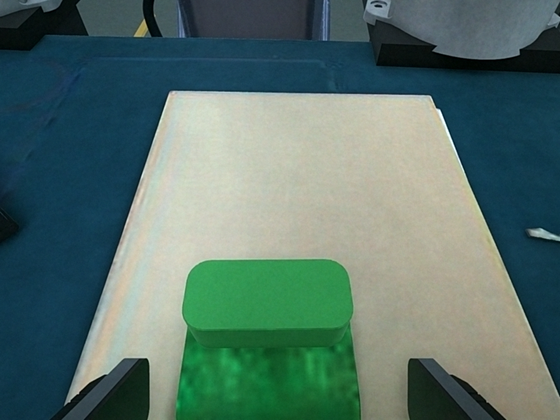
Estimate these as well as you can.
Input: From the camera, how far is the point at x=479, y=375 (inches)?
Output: about 6.3 inches
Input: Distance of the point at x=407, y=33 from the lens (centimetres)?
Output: about 32.3 centimetres
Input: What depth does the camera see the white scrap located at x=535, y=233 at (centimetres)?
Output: about 21.3 centimetres
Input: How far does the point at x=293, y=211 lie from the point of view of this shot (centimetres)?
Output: about 21.4 centimetres
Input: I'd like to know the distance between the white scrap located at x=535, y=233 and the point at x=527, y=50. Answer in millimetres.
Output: about 193 millimetres
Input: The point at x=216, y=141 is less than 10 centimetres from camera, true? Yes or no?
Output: no
